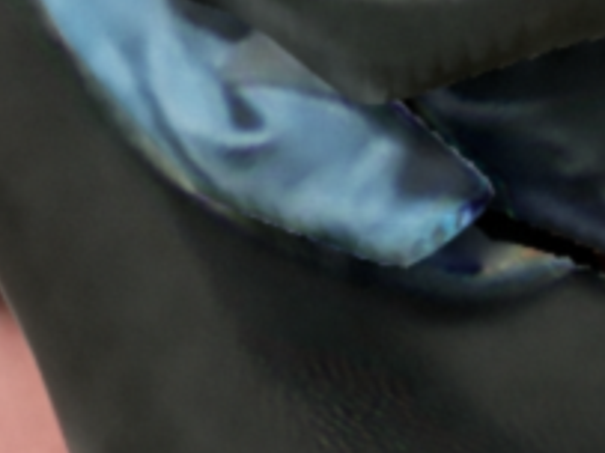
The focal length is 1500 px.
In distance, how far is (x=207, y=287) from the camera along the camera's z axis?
0.857ft

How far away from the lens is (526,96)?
0.855ft

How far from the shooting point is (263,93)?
0.257 meters

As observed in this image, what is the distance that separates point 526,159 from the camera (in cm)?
25.9

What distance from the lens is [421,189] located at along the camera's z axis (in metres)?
0.254

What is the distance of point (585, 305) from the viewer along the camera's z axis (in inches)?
10.53

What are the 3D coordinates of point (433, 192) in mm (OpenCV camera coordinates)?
(22, -6, 254)

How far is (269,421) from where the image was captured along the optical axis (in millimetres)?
243

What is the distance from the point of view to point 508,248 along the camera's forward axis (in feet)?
0.909

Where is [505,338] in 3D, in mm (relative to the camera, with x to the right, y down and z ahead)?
(37, 20, 269)

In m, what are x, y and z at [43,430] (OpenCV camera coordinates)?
(-0.053, 0.042, 0.311)

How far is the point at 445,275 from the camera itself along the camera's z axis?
0.898 ft
